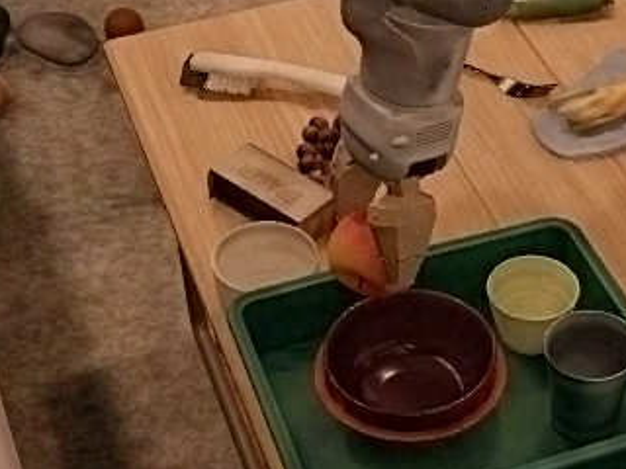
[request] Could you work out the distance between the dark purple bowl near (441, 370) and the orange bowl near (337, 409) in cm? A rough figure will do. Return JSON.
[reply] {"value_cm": 12}
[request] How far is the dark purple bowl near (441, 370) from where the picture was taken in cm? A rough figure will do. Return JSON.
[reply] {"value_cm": 136}
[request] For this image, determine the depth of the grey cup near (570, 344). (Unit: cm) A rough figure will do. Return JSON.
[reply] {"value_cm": 131}
